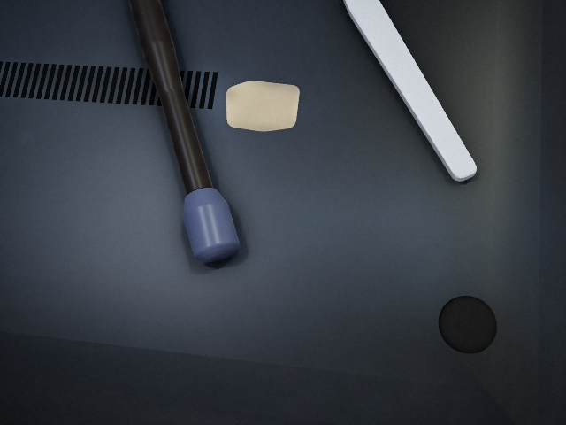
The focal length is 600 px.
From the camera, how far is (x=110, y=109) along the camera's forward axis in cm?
18.2

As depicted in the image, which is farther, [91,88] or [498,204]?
[91,88]

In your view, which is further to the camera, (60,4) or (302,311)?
(60,4)

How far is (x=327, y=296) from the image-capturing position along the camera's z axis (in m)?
0.160

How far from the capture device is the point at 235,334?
0.160 m

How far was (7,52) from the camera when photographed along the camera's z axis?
0.192 meters

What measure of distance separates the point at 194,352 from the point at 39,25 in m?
0.116

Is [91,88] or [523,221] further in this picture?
[91,88]

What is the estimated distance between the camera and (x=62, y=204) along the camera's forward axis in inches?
6.93

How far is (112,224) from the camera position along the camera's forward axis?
0.172 metres

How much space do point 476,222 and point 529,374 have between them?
4.0 cm

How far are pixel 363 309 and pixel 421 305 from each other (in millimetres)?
15

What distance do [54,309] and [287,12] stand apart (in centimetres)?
11.0

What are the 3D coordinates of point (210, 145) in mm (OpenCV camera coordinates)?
(-21, -19, 175)

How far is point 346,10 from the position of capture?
7.14 inches

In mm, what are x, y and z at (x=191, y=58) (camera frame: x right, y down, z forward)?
(-28, -47, 183)

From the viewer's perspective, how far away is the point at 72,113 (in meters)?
0.183
